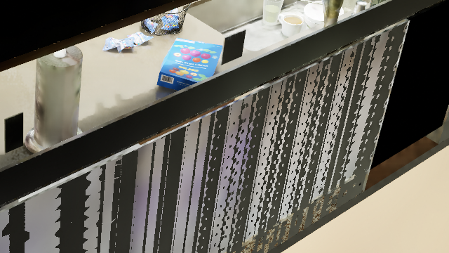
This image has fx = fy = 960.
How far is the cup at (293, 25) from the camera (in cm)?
398.4
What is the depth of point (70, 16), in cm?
250.0
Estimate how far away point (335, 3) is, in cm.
357.1
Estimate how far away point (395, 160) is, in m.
4.641
